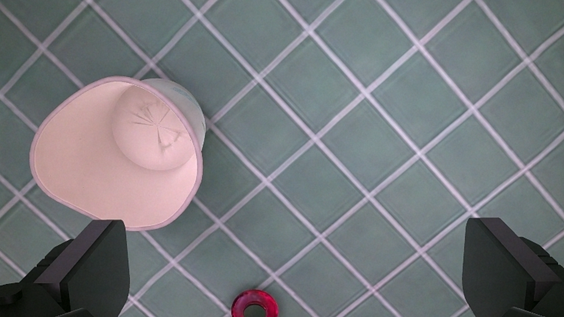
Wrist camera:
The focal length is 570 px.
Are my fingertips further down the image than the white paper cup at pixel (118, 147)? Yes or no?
Yes.
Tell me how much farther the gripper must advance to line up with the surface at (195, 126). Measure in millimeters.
117 mm along the approach axis.
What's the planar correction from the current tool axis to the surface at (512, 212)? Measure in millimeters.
To center the surface at (512, 212) on the tool axis, the gripper moves 131 mm to the right and 57 mm down.
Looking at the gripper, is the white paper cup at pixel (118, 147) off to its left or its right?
Going by the photo, left.
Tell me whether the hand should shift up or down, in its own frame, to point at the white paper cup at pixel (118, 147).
Move the gripper down.
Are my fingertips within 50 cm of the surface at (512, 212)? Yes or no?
yes
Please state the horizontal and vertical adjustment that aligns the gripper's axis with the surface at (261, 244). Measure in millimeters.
Go 19 mm to the left and 79 mm down.
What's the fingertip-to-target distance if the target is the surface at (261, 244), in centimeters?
Looks like 20.1 cm.
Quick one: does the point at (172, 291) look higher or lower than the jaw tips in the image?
In the image, the point at (172, 291) appears lower than the jaw tips.
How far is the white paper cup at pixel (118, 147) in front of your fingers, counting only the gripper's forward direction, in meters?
I'd say 0.177 m.
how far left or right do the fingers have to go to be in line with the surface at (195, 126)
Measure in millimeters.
45 mm to the left, roughly.
